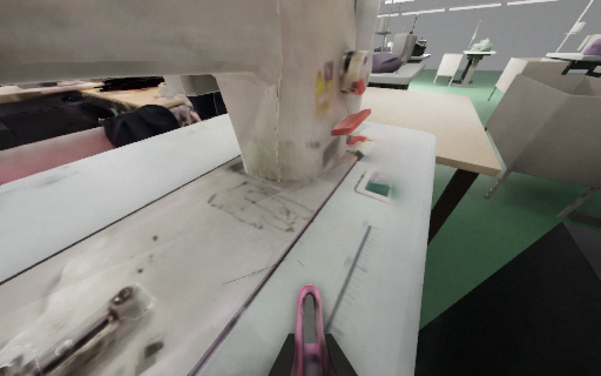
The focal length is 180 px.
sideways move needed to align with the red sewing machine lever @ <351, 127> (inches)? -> right 2.0 inches
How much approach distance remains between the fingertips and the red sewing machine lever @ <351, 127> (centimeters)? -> 9.7 centimeters
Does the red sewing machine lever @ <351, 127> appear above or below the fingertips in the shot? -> above
